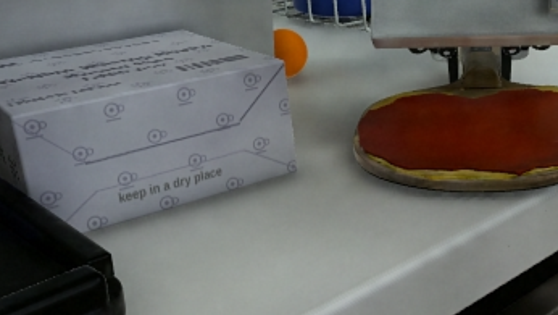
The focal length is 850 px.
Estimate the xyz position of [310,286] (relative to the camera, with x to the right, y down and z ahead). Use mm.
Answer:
(13, 54, 356)

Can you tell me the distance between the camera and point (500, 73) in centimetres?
60.9

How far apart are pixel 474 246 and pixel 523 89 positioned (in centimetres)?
18.7

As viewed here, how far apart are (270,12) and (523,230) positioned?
10.56 inches

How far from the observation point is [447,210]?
414mm

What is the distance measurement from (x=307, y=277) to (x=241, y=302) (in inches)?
1.27

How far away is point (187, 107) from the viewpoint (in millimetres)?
439

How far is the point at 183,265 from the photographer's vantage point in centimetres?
38.6

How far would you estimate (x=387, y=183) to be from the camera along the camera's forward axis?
1.493 feet

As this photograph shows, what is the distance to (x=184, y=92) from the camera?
0.436m

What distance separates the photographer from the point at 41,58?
518 mm

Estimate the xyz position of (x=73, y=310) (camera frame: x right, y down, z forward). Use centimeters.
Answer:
(-7.5, 5.6, 32.0)

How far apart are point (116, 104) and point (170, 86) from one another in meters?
0.029

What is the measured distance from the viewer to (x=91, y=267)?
33.3cm

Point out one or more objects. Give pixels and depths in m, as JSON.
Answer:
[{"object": "red paddle", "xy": [453, 152], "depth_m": 0.456}]

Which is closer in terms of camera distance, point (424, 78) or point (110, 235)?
point (110, 235)
